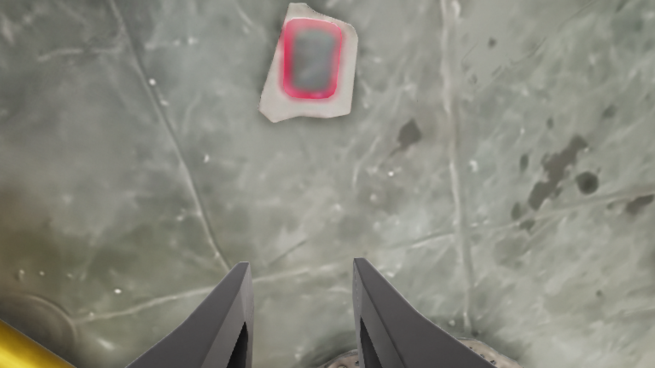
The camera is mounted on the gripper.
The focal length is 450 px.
Q1. Guess how far the point at <652, 47> is from the lens.
A1. Depth: 17.8 cm.

Q2. What is the depth value of the point at <258, 9>?
A2. It's about 15.8 cm away.

Q3. How much is the distance from the point at <652, 47> to the point at <166, 331>?
A3. My estimate is 25.7 cm.

Q4. Quick one: depth of the point at <166, 331>?
A4. That's 23.3 cm.

Q5. Checking: how far is the point at <88, 363> from my camera right now?
A5. 23.8 cm, roughly.

